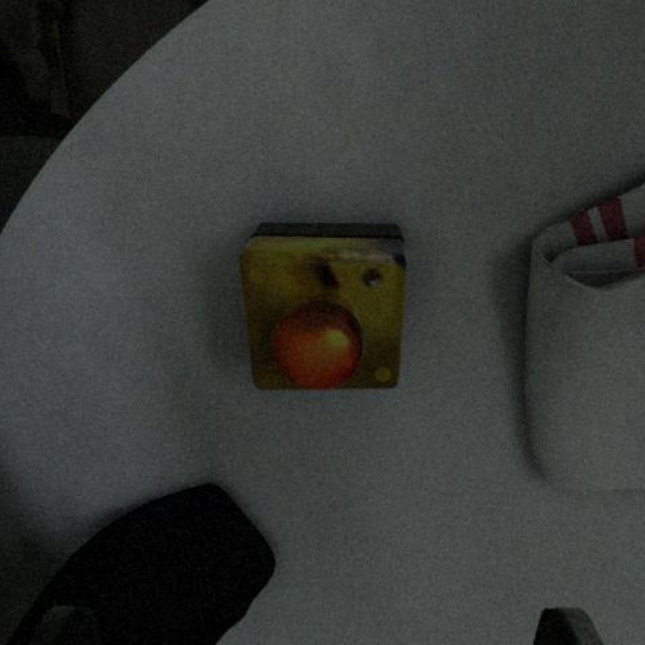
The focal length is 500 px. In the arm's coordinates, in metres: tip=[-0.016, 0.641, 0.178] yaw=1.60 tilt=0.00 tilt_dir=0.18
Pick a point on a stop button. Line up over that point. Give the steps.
Stop button: at (324, 320)
Where the gripper would land: (320, 356)
Error right in the picture ≈ 0.002 m
Error up in the picture ≈ 0.014 m
Picture right, in the arm's axes = (cos(yaw), sin(yaw)) = (cos(1.60), sin(1.60)) = (-0.029, 1.000)
Picture up, in the arm's axes = (-sin(yaw), cos(yaw)) = (-1.000, -0.029)
Move = error right × picture right + error up × picture up = 0.002 × (-0.029, 1.000) + 0.014 × (-1.000, -0.029) = (-0.014, 0.002) m
Target = tip + move = (-0.016, 0.641) + (-0.014, 0.002) = (-0.030, 0.643) m
Length of the move = √((-0.014)² + 0.002²) = 0.014 m
Lined up before the move (within 0.02 m)? 0.014 < 0.02, so yes
